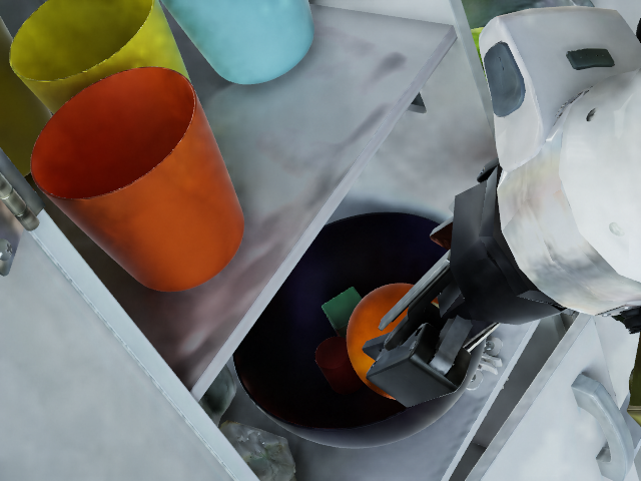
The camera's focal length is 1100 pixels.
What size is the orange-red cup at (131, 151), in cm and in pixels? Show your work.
Actual size: about 10.2 cm
Opposite edges: (75, 95), (235, 255)
Size in pixels = sqrt((235 - 75)^2 + (255 - 95)^2) = 226 px
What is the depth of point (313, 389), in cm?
75.1
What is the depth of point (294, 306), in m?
0.772
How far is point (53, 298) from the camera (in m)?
0.392
